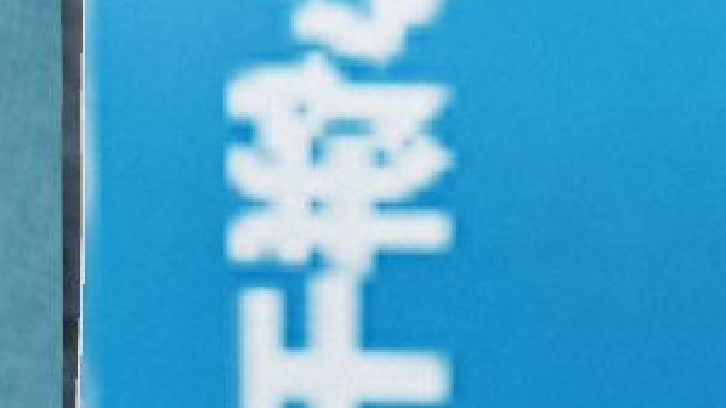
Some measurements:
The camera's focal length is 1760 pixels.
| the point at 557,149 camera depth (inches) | 5 |
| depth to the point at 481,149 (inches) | 5 |
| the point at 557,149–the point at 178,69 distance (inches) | 1 |
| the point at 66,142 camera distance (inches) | 10 |
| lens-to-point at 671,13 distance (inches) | 5 |
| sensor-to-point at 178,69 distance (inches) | 5 |
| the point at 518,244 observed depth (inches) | 5 |
